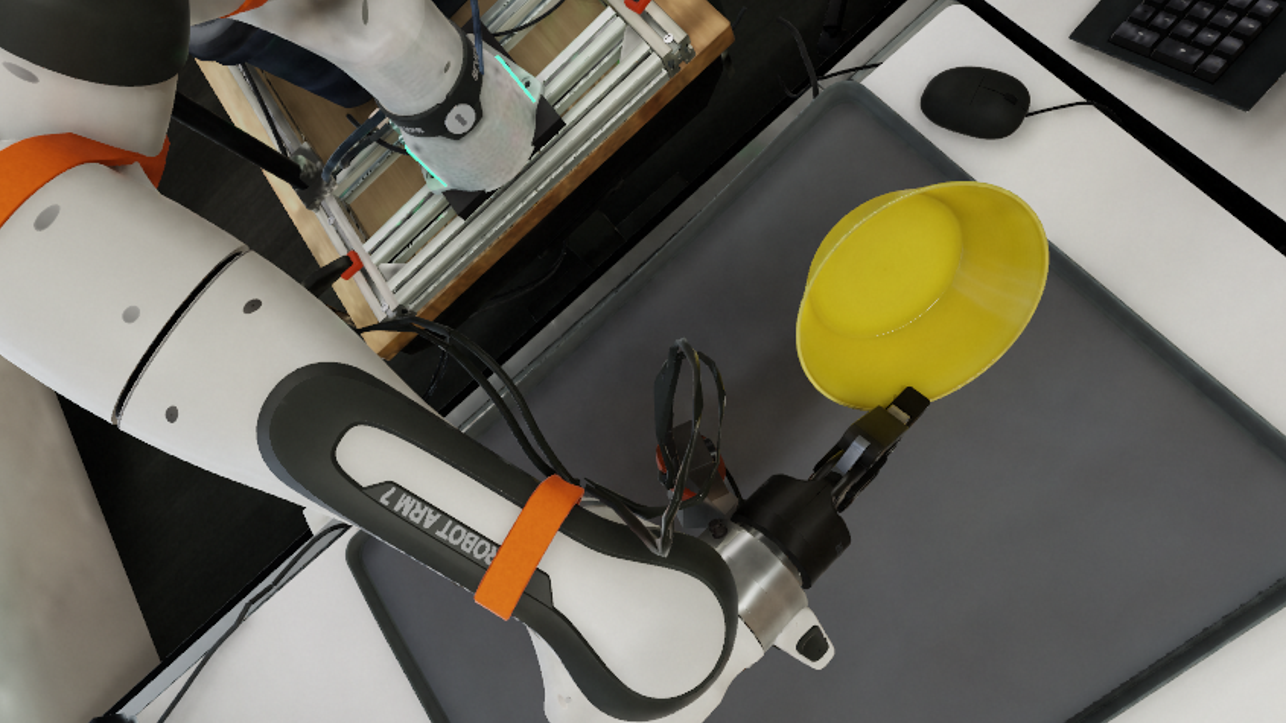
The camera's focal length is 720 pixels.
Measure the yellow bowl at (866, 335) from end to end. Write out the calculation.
True span: about 17.2 cm
Opposite edges: (797, 314), (1046, 274)
Span in pixels = sqrt((1046 - 797)^2 + (314 - 274)^2) = 252 px
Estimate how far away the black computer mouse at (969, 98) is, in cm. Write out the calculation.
True span: about 9.9 cm
Opposite edges: (925, 86), (1025, 115)
Span in pixels = sqrt((1025 - 925)^2 + (115 - 86)^2) = 104 px
Distance = focal length * true span / span in pixels = 720 * 9.9 / 104 = 68.5 cm
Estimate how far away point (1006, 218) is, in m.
0.486
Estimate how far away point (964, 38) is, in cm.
74.4
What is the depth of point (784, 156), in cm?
79.3
